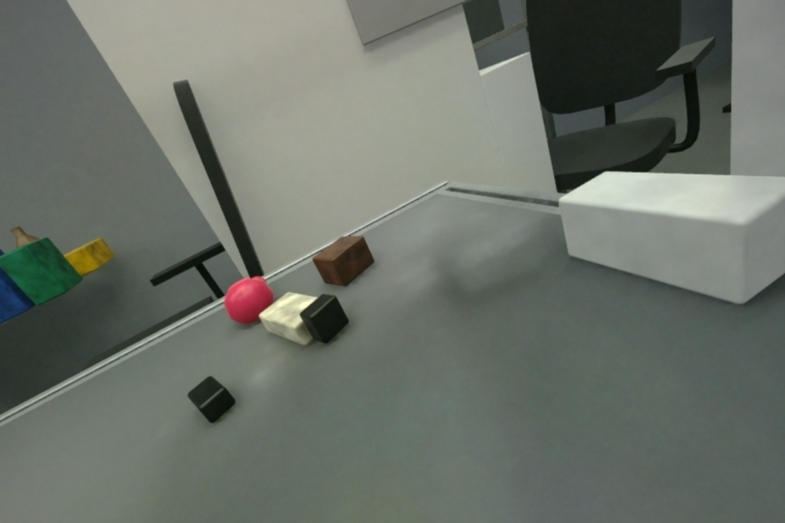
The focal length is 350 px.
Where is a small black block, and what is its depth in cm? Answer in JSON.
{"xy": [219, 400], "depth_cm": 25.6}
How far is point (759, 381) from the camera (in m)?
0.139
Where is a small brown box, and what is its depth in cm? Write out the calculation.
Pixel: (348, 262)
Edges: (321, 277), (366, 244)
Apparent size = √((366 − 321)² + (277 − 244)²) = 56 px
Actual size ≈ 6.2 cm
Distance from the camera = focal length × actual size ÷ apparent size = 350 × 6.2 ÷ 56 = 38.8 cm
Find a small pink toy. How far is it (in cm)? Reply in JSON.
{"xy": [248, 291], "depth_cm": 36.9}
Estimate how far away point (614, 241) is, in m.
0.216
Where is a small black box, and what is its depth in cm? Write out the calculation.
Pixel: (327, 310)
Edges: (311, 302), (337, 333)
Apparent size = √((337 − 311)² + (333 − 302)²) = 40 px
Actual size ≈ 3.4 cm
Distance from the camera = focal length × actual size ÷ apparent size = 350 × 3.4 ÷ 40 = 29.8 cm
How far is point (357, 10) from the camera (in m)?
0.786
